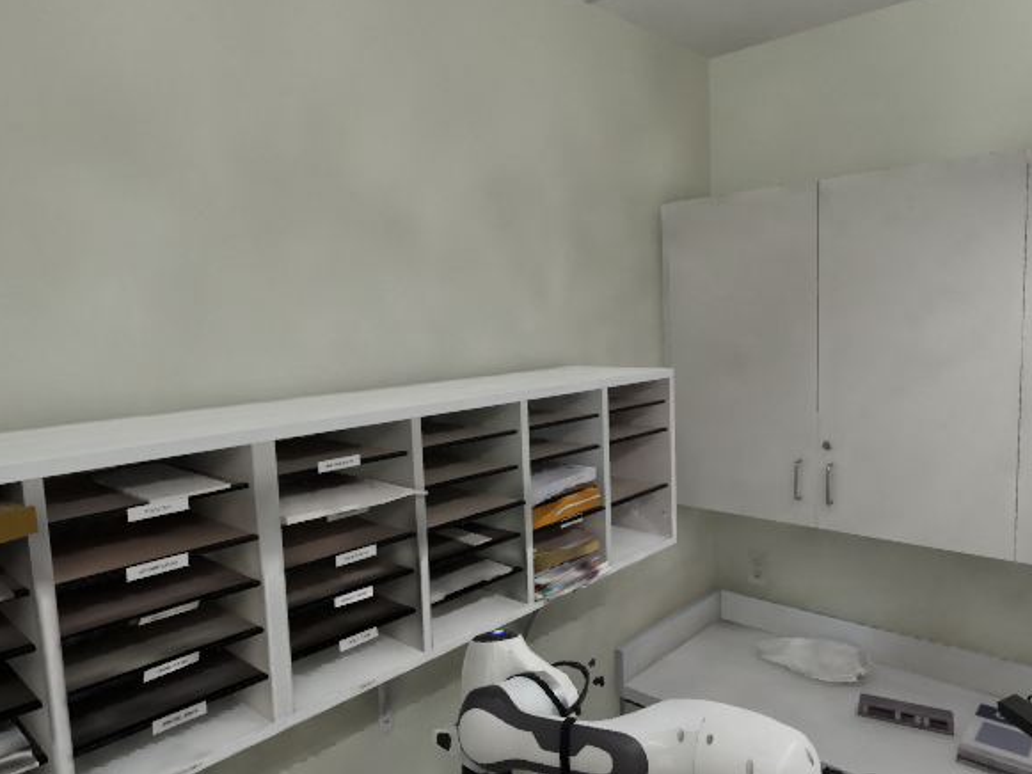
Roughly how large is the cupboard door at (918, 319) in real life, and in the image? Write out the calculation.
Real size ≈ 90.8 cm
Edge pixels: (911, 544), (924, 163)
Apparent size = √((924 − 911)² + (544 − 163)²) = 381 px
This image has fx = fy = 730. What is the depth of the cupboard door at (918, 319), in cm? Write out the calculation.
Distance from the camera = focal length × real size / apparent size = 730 × 90.8 / 381 = 174.0 cm
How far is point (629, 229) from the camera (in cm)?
206.4
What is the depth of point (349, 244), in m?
1.39
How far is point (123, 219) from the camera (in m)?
1.10
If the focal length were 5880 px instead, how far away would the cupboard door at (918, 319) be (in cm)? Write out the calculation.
Distance from the camera = focal length × real size / apparent size = 5880 × 90.8 / 381 = 1401.3 cm
